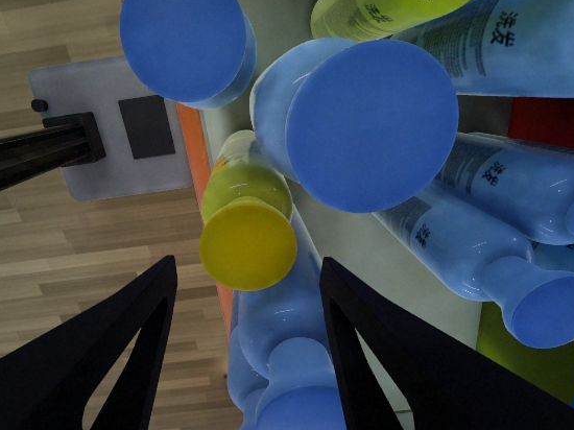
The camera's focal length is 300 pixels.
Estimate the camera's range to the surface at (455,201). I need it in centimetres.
21.6
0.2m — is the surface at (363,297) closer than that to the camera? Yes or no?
yes
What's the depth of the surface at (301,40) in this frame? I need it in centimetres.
25.8
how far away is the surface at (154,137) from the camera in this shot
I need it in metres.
0.941
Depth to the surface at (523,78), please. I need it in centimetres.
15.1
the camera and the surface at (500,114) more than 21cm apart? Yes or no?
yes
